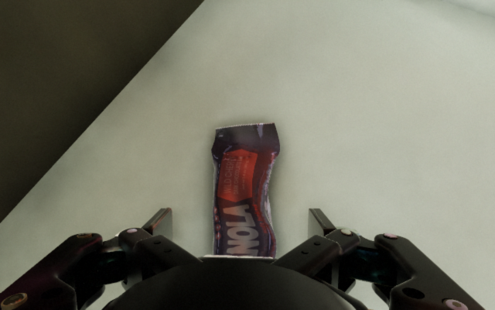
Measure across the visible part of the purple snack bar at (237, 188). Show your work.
Actual size: about 4.0 cm
Opposite edges: (213, 188), (268, 189)
Apparent size = sqrt((268 - 213)^2 + (189 - 188)^2) = 55 px
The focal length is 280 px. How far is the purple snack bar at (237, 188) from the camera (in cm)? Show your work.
Depth = focal length * actual size / apparent size = 280 * 4.0 / 55 = 20.4 cm
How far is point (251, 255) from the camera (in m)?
0.184
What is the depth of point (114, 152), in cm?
23.3
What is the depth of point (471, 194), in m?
0.219
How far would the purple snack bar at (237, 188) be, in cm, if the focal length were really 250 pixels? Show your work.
Depth = focal length * actual size / apparent size = 250 * 4.0 / 55 = 18.2 cm
